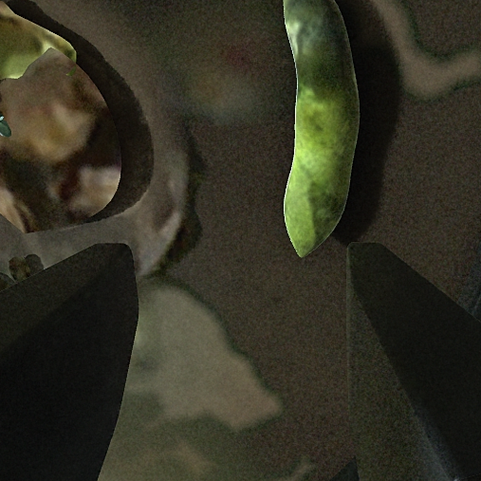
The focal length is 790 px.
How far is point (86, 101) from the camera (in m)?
0.14
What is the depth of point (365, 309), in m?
0.07
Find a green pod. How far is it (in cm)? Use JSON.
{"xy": [339, 98], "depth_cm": 13.3}
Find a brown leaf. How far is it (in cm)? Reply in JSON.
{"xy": [63, 117], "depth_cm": 14.0}
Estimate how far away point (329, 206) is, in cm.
14.1
